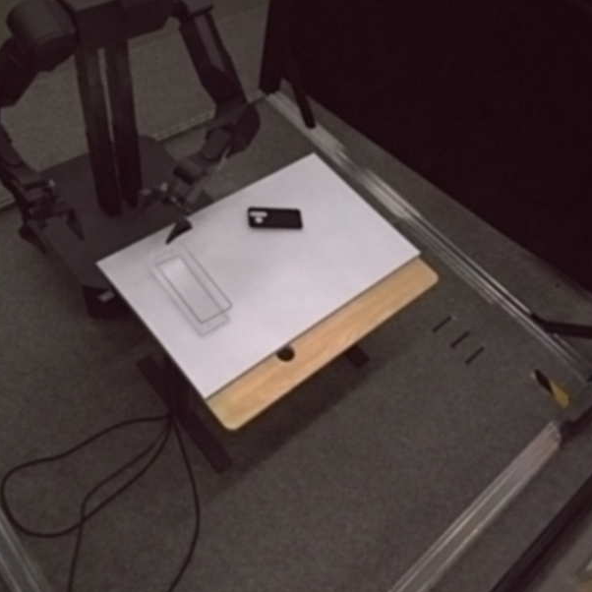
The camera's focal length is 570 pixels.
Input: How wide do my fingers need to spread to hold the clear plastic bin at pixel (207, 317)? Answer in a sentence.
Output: Measured across, the clear plastic bin at pixel (207, 317) comes to 11 cm.
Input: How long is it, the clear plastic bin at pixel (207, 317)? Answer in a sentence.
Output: The longest visible dimension of the clear plastic bin at pixel (207, 317) is 27 cm.
